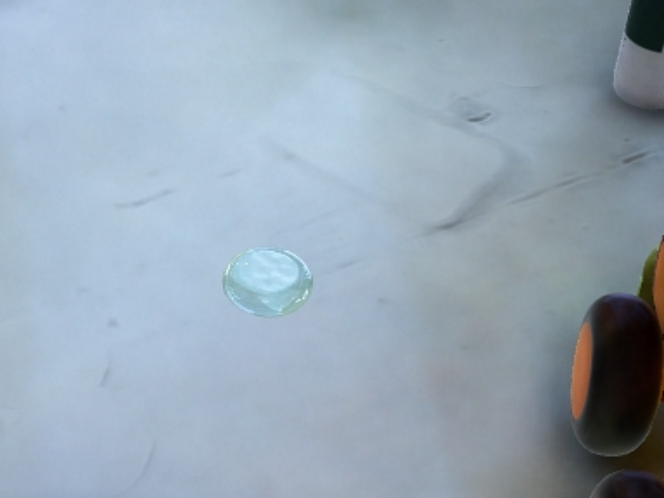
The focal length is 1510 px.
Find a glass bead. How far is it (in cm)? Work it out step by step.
Position in the image: (253, 274)
Edges: (223, 282), (312, 282)
Size in pixels = 312 - 223 = 89 px
Physical size ≈ 1.8 cm
Depth = focal length * physical size / size in pixels = 1510 * 1.8 / 89 = 30.5 cm
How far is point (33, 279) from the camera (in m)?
0.316
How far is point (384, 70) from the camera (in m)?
0.377
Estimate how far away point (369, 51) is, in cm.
38.4
